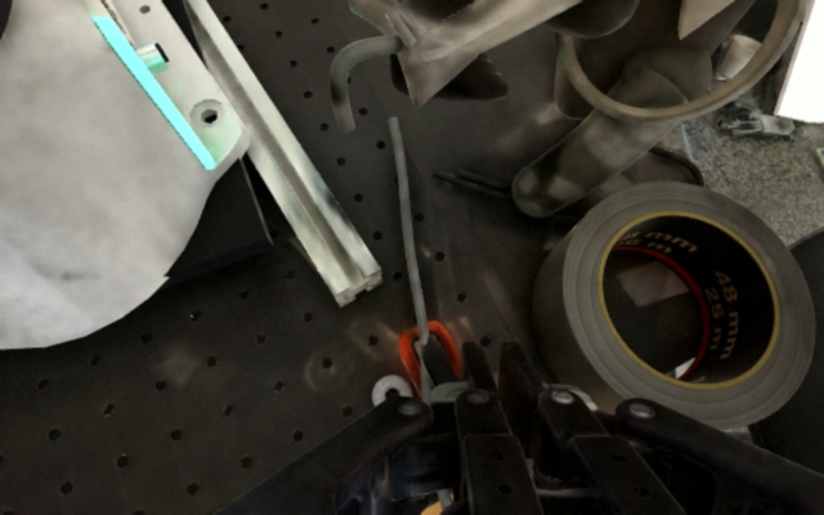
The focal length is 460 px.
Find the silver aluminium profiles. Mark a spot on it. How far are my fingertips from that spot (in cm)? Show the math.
Where the fingertips would meet: at (489, 366), depth ~ 16.6 cm
Silver aluminium profiles: at (337, 255), depth ~ 22.7 cm
Forward = object depth - fingertip depth = 22.7 - 16.6 = 6.1 cm
Right of the fingertips ~ -6.4 cm
Down from the fingertips ~ -4.0 cm
Straight-line distance = sqrt(forward**2 + right**2 + down**2) = sqrt(6.1**2 + (-6.4)**2 + (-4.0)**2) = 9.7 cm
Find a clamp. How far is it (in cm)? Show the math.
Location: (440, 354)
Edges: (405, 368), (454, 346)
Span in the image = sqrt((454 - 405)**2 + (368 - 346)**2) = 54 px
Real span ~ 2.6 cm
Depth = focal length * real span / span in the image = 460 * 2.6 / 54 = 22.1 cm
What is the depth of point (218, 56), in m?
0.265
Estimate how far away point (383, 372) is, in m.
0.227
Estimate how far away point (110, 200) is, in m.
0.170
